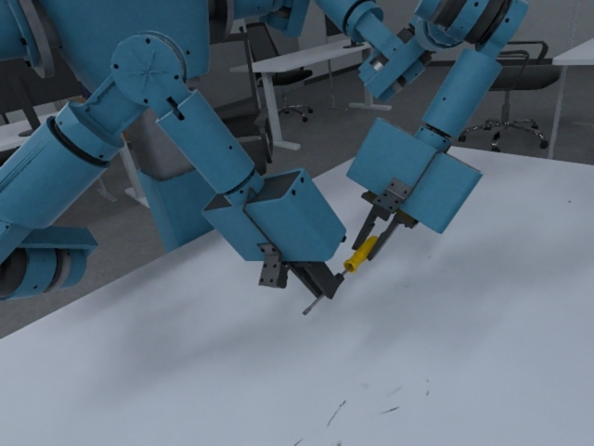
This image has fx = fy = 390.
Measured from the camera, is the yellow screwdriver handle near (359, 256) farther than pixel (148, 76)?
Yes

What's the camera depth reading for pixel (32, 269)? A rough figure will do.
44 cm

Is pixel (273, 352) nearer the camera than pixel (45, 27), or is it the reverse?
Pixel (273, 352)

Give me the depth of pixel (337, 325). A rough figure will do.
52 cm

Identify whichever of pixel (146, 284) and pixel (431, 421) lies farther from the camera.
Pixel (146, 284)

What's the spatial distance between the yellow screwdriver handle near (359, 256) and pixel (431, 421)? A rough figure will do.
21 cm

